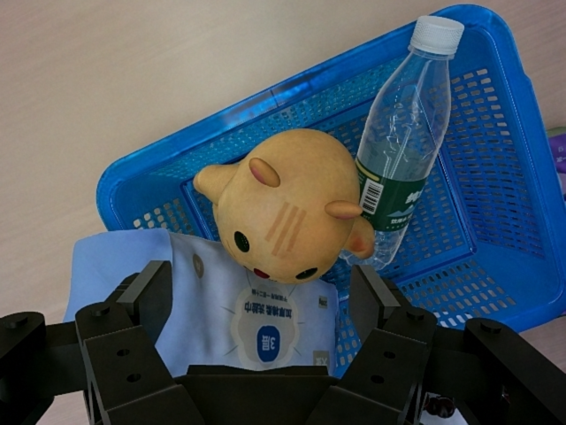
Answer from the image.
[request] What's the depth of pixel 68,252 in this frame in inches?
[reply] 17.5
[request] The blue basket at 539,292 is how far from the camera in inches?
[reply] 13.4
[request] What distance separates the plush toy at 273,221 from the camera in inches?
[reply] 8.5
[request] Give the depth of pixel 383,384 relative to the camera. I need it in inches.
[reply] 2.8
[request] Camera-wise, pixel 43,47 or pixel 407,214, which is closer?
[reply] pixel 407,214
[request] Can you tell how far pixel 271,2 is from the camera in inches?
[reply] 14.8
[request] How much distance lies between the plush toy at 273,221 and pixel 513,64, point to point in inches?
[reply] 8.8
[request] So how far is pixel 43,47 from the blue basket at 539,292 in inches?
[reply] 21.1
